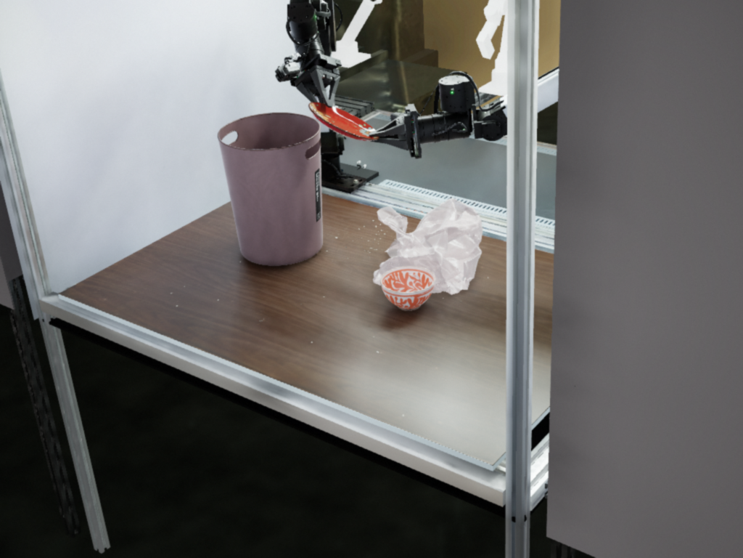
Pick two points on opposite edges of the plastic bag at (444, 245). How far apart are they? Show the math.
True span ≈ 18.8 cm
Edges: (392, 242), (478, 247)
Span in the image = √((478 − 392)² + (247 − 242)²) = 86 px
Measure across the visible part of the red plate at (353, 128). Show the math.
True span ≈ 15.4 cm
Edges: (308, 105), (376, 139)
Span in the image = √((376 − 308)² + (139 − 105)²) = 76 px
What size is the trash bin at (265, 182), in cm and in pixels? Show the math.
True span ≈ 35.2 cm
Edges: (268, 112), (272, 265)
Span in the image = √((272 − 268)² + (265 − 112)²) = 153 px
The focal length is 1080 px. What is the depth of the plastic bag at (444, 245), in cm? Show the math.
Distance = focal length × true span ÷ span in the image = 1080 × 18.8 ÷ 86 = 236.1 cm
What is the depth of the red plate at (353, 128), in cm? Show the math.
Distance = focal length × true span ÷ span in the image = 1080 × 15.4 ÷ 76 = 218.8 cm
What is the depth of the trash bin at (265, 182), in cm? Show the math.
Distance = focal length × true span ÷ span in the image = 1080 × 35.2 ÷ 153 = 248.5 cm
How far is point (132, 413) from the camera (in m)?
3.25
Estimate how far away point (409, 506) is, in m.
2.81
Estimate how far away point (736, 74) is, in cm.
119.8
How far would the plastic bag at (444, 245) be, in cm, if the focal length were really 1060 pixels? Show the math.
Distance = focal length × true span ÷ span in the image = 1060 × 18.8 ÷ 86 = 231.7 cm
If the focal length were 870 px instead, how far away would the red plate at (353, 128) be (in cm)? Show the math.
Distance = focal length × true span ÷ span in the image = 870 × 15.4 ÷ 76 = 176.3 cm
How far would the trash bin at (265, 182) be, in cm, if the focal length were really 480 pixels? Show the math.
Distance = focal length × true span ÷ span in the image = 480 × 35.2 ÷ 153 = 110.4 cm
